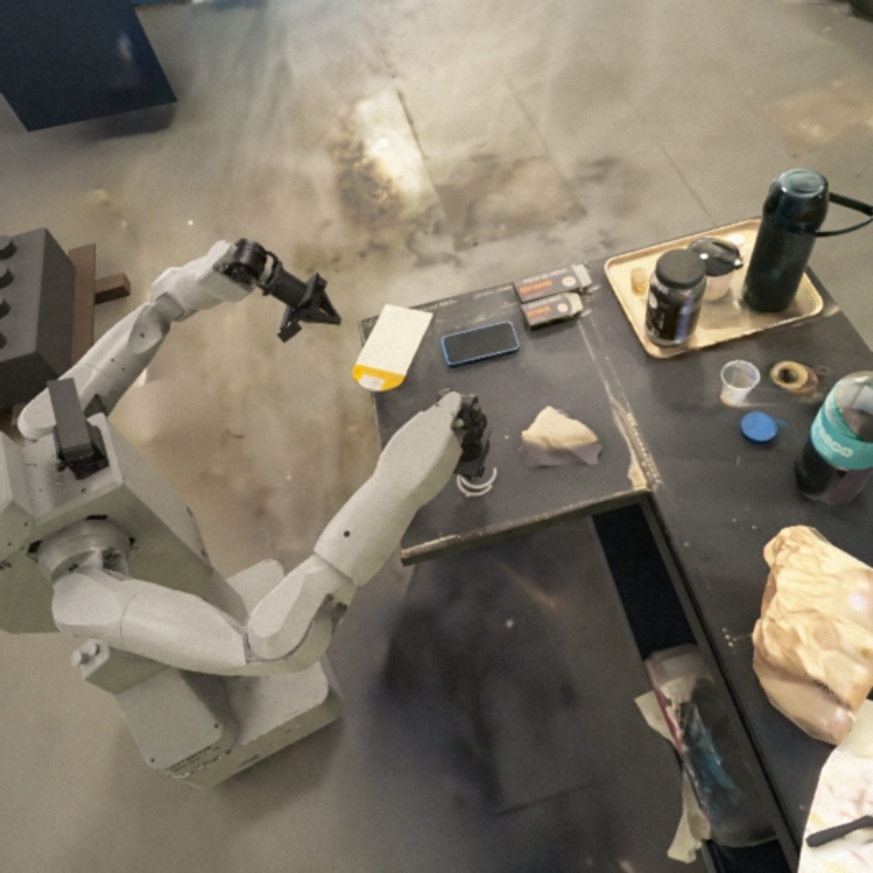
Input: Do you know how wide the translucent plastic cup at (737, 379) is?
Output: 0.07 m
Input: I'd like to know the distance between the crumpled brown paper bag at (810, 602) and the dark thermos at (774, 255).
Output: 0.66 m
Input: Hey, how wide's the white cloth at (557, 439)?
Output: 0.14 m
Input: At what distance from the camera does the crumpled brown paper bag at (810, 602) appear?
Output: 1.12 m
